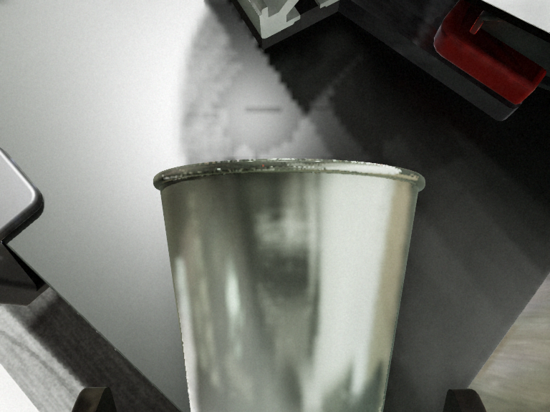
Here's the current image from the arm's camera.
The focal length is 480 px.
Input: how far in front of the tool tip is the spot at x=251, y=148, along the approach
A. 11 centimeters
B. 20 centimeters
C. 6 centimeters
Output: C. 6 centimeters
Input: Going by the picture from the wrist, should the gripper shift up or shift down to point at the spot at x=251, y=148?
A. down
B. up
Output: B. up
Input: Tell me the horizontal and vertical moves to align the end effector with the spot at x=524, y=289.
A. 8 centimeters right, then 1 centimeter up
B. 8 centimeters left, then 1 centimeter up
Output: A. 8 centimeters right, then 1 centimeter up
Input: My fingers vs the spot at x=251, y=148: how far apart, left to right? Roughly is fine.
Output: 1 centimeter left
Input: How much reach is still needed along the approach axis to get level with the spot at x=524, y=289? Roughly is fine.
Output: 2 centimeters
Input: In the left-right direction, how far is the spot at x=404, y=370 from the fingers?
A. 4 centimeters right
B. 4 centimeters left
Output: A. 4 centimeters right
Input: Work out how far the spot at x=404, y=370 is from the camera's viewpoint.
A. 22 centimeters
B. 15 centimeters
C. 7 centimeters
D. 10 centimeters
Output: B. 15 centimeters
